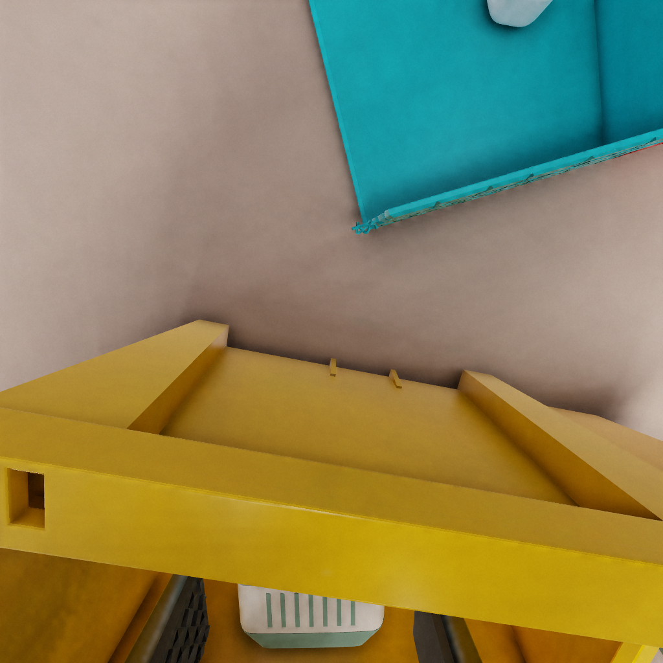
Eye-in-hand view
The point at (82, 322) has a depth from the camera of 10.3 cm.
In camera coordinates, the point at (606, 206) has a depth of 9.4 cm.
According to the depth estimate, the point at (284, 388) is 7.8 cm from the camera.
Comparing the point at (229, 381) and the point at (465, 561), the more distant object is the point at (229, 381).
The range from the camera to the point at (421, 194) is 9.2 cm.
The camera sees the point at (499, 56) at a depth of 8.4 cm.
